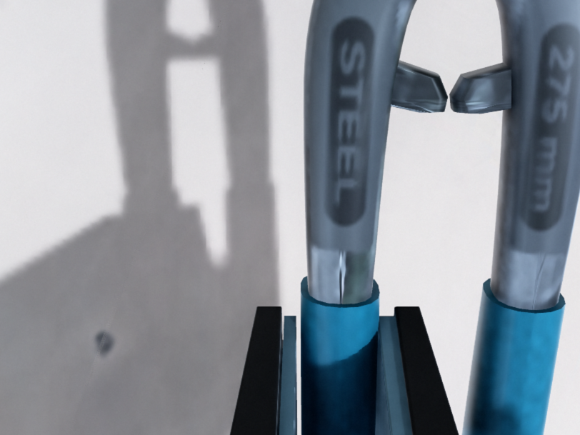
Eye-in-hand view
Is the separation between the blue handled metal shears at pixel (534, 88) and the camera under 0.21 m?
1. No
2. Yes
2. Yes
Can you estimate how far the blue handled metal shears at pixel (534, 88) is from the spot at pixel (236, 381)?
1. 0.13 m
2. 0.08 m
1. 0.13 m
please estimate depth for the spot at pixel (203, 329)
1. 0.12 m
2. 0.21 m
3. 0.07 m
2. 0.21 m
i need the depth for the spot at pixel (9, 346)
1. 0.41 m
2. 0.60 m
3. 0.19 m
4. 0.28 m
3. 0.19 m
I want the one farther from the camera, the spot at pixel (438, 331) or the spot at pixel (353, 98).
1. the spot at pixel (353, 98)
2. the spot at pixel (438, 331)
2. the spot at pixel (438, 331)
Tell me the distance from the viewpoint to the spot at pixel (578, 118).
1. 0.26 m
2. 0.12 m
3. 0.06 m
2. 0.12 m
